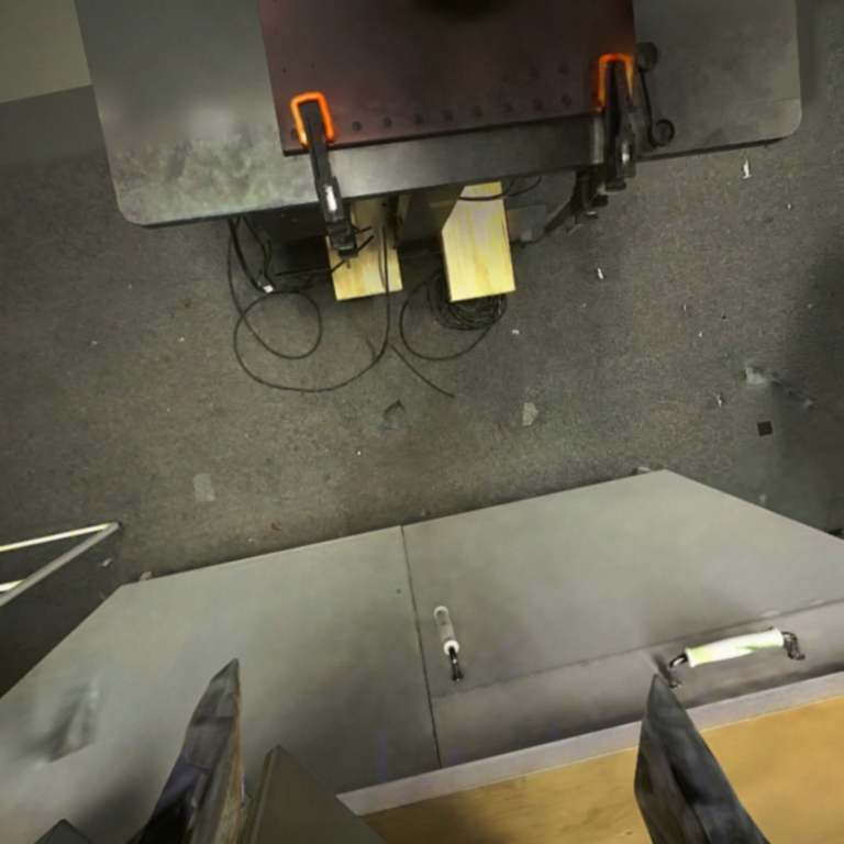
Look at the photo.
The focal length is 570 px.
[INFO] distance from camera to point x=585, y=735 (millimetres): 489
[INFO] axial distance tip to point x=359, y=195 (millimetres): 405
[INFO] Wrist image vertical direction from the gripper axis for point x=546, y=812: down
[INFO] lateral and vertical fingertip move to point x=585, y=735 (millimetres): 137 right, 305 down
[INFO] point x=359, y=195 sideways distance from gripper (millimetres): 57 left
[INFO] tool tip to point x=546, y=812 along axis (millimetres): 231
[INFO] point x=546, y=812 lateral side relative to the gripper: right
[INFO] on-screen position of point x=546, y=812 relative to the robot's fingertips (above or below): below
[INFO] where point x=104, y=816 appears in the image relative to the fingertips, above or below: below
